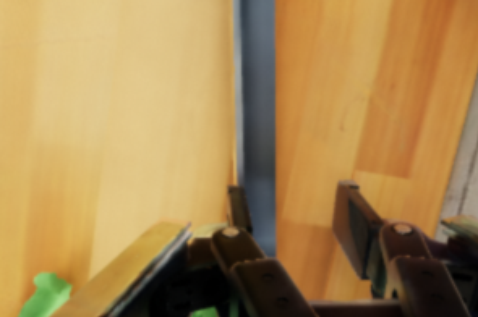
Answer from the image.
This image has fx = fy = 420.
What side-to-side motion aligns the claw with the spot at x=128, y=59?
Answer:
Left by 67 mm
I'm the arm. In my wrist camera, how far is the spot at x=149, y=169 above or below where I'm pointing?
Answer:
Up by 5 mm
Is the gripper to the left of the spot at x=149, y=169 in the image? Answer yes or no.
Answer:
No
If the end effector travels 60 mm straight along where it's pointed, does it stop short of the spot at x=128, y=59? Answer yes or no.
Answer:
No
